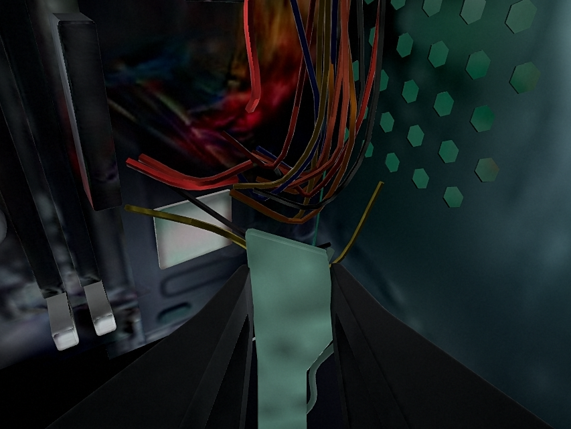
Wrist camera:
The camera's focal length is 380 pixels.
proximity winner point (496, 277) vs point (316, 26): point (496, 277)
point (539, 161) depth value (m): 0.11
estimated depth of the grey-green flat strip at (294, 319) (m): 0.12
deeper of point (498, 326) and point (212, 309): point (498, 326)
point (457, 317) depth estimate (m): 0.15
point (154, 263) distance from viewpoint (m): 0.17
